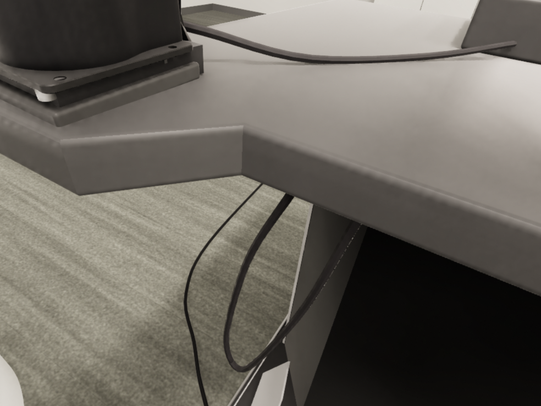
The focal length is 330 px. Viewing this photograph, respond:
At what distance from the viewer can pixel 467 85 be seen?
26.1 centimetres

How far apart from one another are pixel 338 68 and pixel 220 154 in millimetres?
147

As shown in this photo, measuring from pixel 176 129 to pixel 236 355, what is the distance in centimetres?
81.7

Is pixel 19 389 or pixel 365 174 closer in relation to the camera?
pixel 19 389

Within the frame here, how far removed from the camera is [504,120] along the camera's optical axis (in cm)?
21.0

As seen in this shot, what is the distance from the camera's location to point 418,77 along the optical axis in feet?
0.876

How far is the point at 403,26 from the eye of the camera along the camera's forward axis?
44.8 cm

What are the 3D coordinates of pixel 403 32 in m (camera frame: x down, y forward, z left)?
(-0.215, 0.414, -0.168)

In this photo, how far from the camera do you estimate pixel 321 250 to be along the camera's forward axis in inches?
18.00

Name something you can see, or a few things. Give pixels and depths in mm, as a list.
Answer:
- black cable [255,242]: 232 mm

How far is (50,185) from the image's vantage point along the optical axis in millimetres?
1331

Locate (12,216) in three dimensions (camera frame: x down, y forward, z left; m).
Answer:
(0.047, 1.181, 0.913)

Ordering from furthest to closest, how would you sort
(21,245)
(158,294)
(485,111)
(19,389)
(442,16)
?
(21,245)
(158,294)
(442,16)
(485,111)
(19,389)

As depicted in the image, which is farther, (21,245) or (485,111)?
(21,245)

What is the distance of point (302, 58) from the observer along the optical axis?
262 mm

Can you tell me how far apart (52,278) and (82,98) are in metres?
1.037

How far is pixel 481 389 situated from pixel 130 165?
15.99 inches

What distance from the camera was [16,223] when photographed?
1.158 metres
